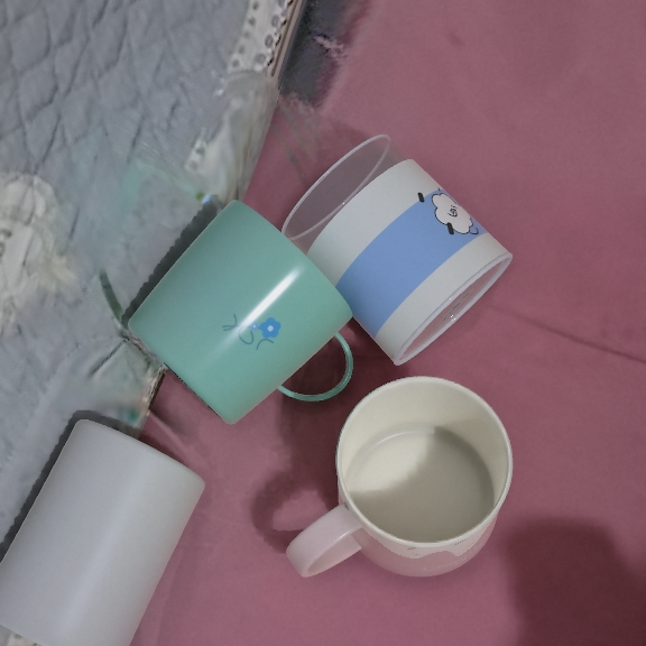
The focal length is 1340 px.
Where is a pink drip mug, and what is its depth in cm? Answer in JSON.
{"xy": [440, 509], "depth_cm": 70.5}
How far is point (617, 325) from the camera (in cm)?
73.9
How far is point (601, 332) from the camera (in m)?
0.739
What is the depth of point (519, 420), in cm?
72.4
